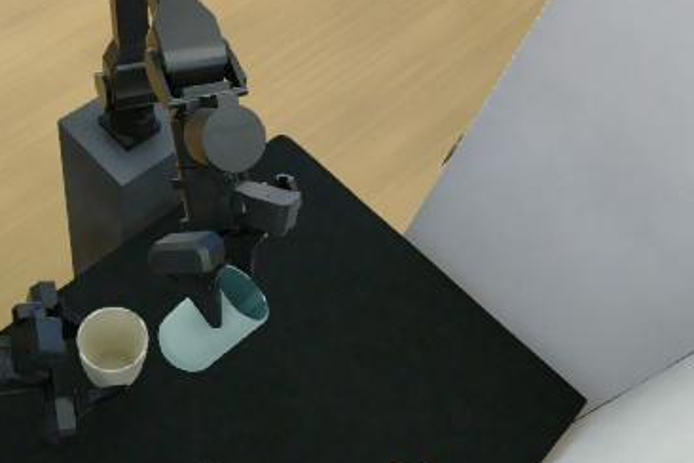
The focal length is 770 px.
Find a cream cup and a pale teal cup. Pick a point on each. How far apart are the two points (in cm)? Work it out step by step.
Cream cup: at (118, 329), depth ≈ 91.6 cm
Pale teal cup: at (237, 321), depth ≈ 74.5 cm
Gap in the image plane ≈ 15.2 cm
Depth gap = 91.6 − 74.5 = 17.1 cm
Distance = √(gap in the image plane² + depth gap²) = √(15.2² + 17.1²) = 22.9 cm
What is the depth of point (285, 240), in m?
1.177
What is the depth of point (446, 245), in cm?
118.1
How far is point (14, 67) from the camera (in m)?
2.139
